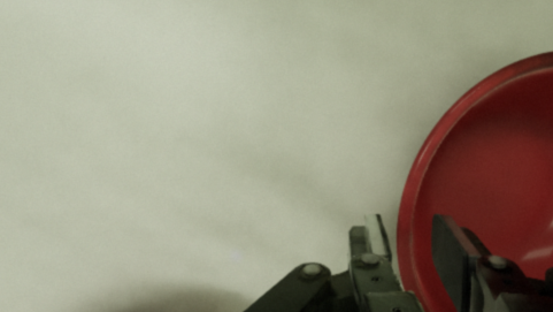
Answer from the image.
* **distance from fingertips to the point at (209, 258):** 11.7 centimetres
